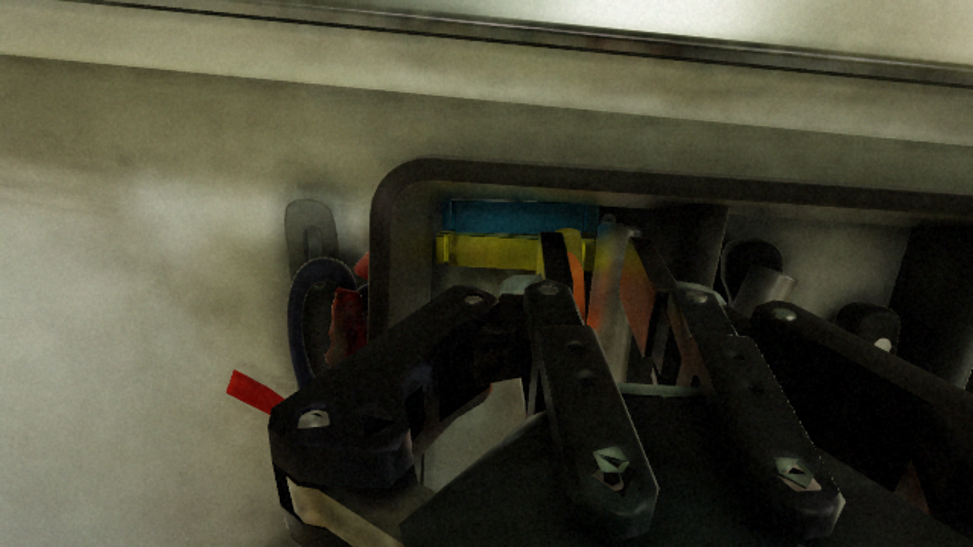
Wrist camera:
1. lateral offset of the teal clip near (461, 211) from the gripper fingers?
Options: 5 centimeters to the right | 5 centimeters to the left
5 centimeters to the left
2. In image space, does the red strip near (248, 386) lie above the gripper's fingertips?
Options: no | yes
no
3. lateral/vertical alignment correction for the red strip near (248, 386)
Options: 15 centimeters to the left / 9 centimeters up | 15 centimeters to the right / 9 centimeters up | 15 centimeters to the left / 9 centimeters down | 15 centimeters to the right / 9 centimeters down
15 centimeters to the left / 9 centimeters down
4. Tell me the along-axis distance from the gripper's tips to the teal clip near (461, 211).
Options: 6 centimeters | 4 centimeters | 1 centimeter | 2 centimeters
4 centimeters
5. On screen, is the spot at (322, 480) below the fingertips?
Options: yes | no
yes
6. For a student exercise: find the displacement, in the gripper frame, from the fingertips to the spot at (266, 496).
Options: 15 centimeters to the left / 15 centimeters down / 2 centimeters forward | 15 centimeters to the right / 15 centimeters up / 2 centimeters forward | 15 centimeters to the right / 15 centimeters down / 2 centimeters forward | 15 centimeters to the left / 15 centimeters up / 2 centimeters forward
15 centimeters to the left / 15 centimeters down / 2 centimeters forward
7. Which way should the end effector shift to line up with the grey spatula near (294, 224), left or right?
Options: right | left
left
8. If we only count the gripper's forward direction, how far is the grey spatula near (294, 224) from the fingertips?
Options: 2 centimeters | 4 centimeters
4 centimeters
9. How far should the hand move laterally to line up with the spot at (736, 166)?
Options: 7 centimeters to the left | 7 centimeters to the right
7 centimeters to the right
